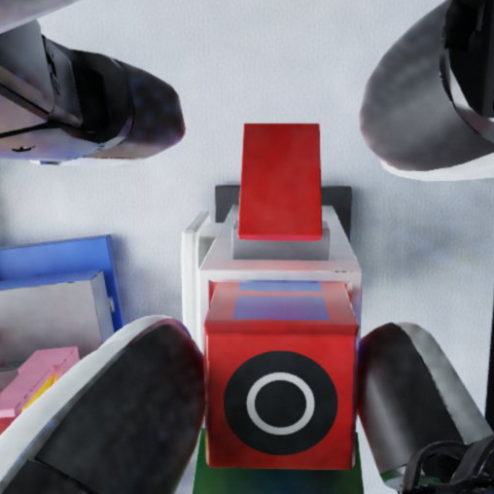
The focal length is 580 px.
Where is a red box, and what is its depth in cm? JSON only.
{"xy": [272, 377], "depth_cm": 11.0}
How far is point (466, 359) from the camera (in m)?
0.234
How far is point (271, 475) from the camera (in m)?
0.131
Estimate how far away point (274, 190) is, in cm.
12.8
